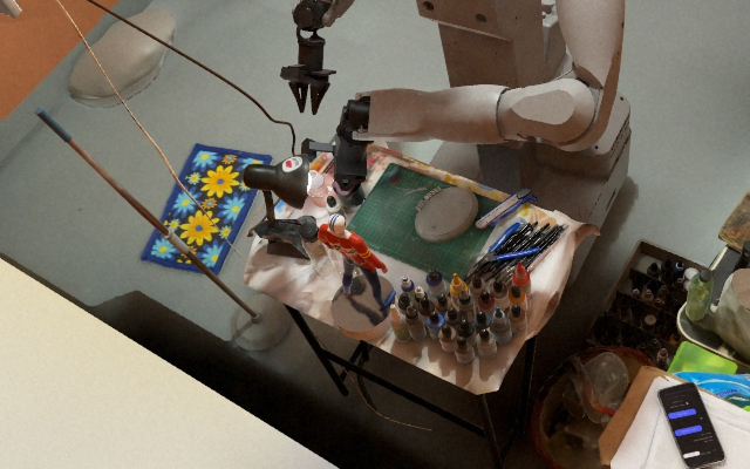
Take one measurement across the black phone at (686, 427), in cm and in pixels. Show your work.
Real size ≈ 7.9 cm
Edges: (671, 434), (710, 418)
Apparent size = √((710 - 671)² + (434 - 418)²) = 42 px
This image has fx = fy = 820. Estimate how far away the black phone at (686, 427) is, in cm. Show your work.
Distance = focal length · real size / apparent size = 820 · 7.9 / 42 = 154.2 cm
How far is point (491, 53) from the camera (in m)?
1.82
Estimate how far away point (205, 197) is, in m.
2.87
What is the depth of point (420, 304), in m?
1.62
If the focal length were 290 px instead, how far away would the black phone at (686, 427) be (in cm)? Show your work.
Distance = focal length · real size / apparent size = 290 · 7.9 / 42 = 54.5 cm
